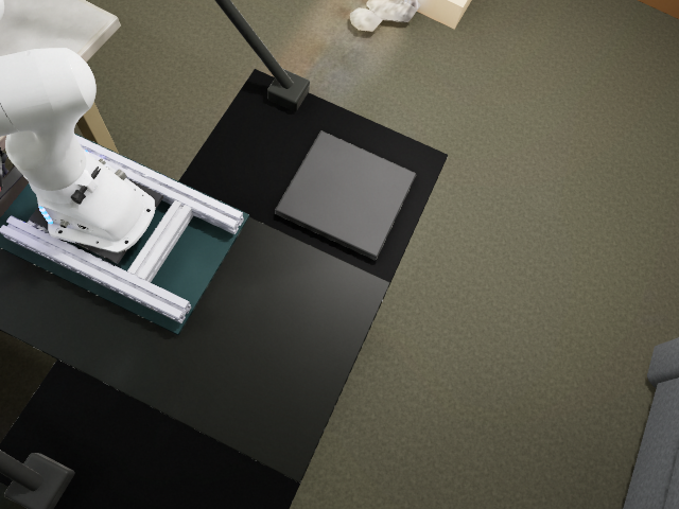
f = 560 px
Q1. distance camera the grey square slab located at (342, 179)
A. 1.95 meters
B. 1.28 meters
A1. B

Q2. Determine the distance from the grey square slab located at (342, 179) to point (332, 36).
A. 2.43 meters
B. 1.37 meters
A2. B

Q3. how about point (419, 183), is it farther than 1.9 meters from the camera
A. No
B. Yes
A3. A

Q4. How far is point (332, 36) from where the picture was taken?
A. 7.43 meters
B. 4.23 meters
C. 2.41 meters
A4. C

